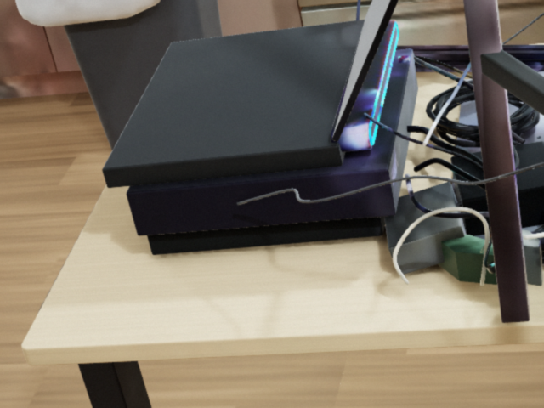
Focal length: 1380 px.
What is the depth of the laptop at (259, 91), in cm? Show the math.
Physical span: about 33.6 cm
Endpoints: (137, 103), (388, 80)
Span in pixels = sqrt((388 - 137)^2 + (103 - 80)^2) = 252 px
Depth = focal length * physical span / span in pixels = 1380 * 33.6 / 252 = 184.0 cm
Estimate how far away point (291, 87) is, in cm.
177.0
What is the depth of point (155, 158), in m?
1.674
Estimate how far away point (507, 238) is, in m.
1.427
